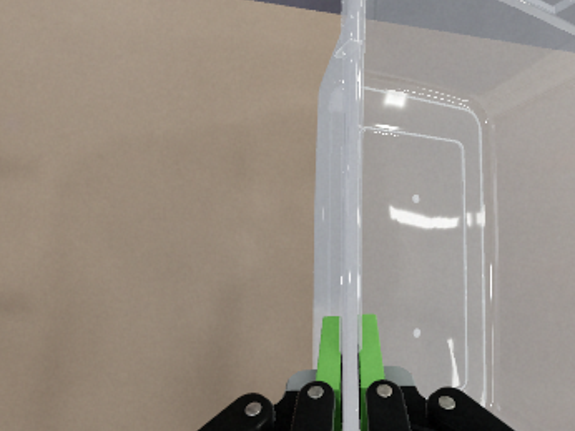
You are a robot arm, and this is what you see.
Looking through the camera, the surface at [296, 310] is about 27.1 cm away.
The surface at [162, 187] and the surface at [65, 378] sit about 13.7 cm from each other.
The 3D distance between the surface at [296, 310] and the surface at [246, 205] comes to 8.7 cm.
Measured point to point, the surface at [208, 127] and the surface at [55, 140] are 9.5 cm apart.
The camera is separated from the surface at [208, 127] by 27.1 cm.
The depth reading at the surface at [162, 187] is 26.8 cm.
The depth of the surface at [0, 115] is 26.4 cm.
